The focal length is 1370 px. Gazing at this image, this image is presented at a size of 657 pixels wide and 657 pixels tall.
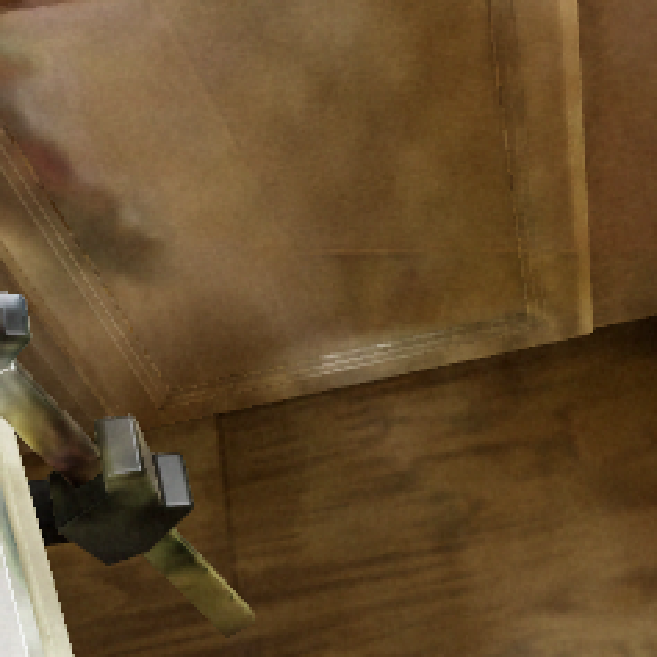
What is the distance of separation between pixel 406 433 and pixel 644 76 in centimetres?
49.6

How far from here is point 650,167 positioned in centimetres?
101.6

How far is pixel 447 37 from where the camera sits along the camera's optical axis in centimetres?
85.7

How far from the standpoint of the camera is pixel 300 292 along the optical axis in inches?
42.74

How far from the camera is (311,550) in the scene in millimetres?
1273

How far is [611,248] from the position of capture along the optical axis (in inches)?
43.48

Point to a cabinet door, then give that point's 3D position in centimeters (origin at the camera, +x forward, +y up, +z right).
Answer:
[203, 54], at (84.4, 16.8, -7.6)

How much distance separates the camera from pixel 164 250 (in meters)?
1.015

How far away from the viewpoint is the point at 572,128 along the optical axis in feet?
3.086

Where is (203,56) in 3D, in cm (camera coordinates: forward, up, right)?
(84.6, 16.6, -7.6)

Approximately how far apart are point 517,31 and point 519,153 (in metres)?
0.129

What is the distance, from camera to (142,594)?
1284 mm

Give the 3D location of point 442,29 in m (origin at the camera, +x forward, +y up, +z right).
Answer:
(0.850, 0.187, 0.071)
